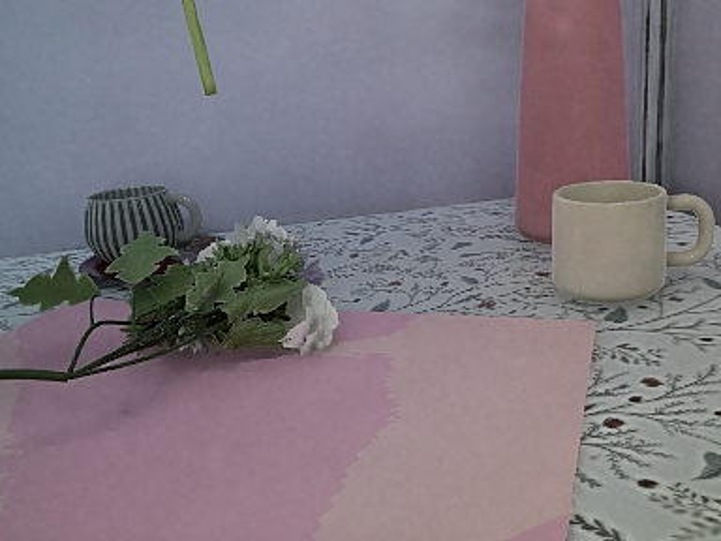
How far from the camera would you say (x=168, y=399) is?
0.466m

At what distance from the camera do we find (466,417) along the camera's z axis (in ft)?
1.314

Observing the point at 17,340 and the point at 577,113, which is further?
the point at 577,113

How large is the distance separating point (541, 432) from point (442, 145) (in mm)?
608

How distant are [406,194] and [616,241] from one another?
44.2 centimetres

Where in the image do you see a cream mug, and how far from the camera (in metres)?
(609, 260), 0.534 metres

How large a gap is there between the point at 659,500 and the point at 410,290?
1.123ft

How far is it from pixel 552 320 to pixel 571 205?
0.094 metres

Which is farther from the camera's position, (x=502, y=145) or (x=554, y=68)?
(x=502, y=145)

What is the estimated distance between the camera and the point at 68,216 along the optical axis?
2.960 feet

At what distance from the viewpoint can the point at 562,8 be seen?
0.650 meters

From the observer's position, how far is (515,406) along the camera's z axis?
0.406m

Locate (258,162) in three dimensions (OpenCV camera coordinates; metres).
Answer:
(-0.132, -0.140, 0.908)

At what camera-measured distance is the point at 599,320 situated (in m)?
0.524

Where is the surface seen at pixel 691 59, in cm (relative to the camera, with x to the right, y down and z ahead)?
(42.1, -26.8, 85.3)

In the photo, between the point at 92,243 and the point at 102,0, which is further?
the point at 102,0

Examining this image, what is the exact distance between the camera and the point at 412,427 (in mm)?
397

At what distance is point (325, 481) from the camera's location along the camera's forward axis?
357 millimetres
